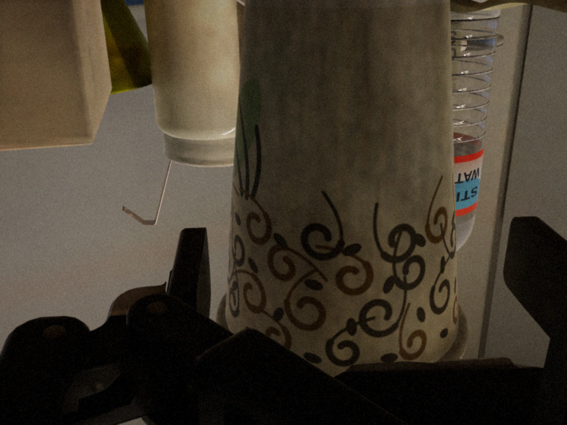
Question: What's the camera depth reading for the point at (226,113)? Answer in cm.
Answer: 36.8

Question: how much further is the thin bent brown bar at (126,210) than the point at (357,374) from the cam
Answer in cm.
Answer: 59.1

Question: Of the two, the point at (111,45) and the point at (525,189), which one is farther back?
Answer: point at (525,189)

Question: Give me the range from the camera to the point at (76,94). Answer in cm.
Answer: 22.3

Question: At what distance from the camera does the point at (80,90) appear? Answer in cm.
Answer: 22.3

